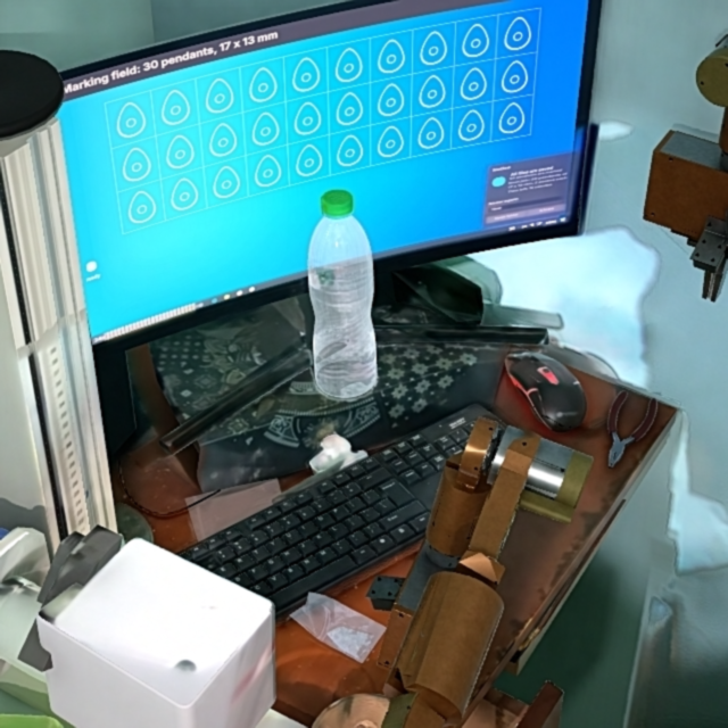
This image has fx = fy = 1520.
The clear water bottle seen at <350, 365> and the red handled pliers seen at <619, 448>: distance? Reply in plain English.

Between the clear water bottle seen at <350, 365> and the red handled pliers seen at <619, 448>, the distance is 0.31 m.

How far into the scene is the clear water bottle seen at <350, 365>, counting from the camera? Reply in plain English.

Measured from the camera, the clear water bottle seen at <350, 365> is 1.56 m away.

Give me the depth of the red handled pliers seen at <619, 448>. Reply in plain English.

The red handled pliers seen at <619, 448> have a depth from the camera of 1.64 m.

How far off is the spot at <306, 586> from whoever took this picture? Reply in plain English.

The spot at <306, 586> has a depth from the camera of 1.47 m.

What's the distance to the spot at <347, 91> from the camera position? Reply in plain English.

The image puts the spot at <347, 91> at a depth of 1.44 m.

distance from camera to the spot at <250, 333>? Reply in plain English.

The camera sees the spot at <250, 333> at a depth of 1.68 m.

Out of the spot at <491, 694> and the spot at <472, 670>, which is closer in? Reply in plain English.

Of the spot at <472, 670> and the spot at <491, 694>, the one nearer the lens is the spot at <472, 670>.

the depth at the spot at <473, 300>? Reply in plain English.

The depth of the spot at <473, 300> is 1.64 m.

